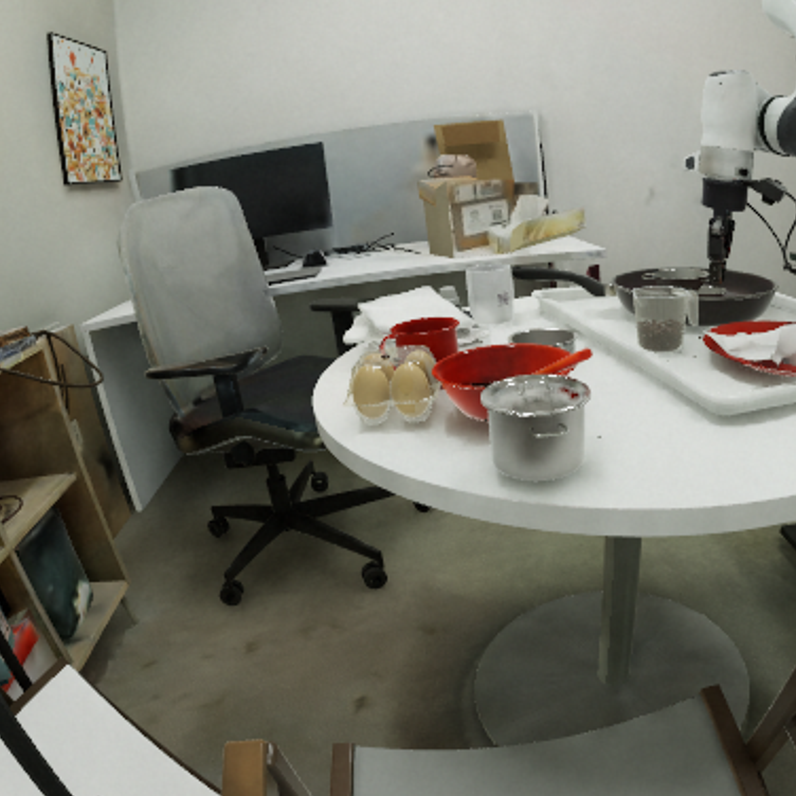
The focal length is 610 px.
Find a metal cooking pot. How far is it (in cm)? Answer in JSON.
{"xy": [519, 439], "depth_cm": 52.4}
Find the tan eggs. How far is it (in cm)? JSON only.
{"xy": [382, 390], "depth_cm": 67.4}
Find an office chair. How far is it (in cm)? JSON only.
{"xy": [191, 320], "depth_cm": 159.4}
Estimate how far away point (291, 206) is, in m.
2.265
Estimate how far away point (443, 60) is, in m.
2.253
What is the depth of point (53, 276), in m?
1.737
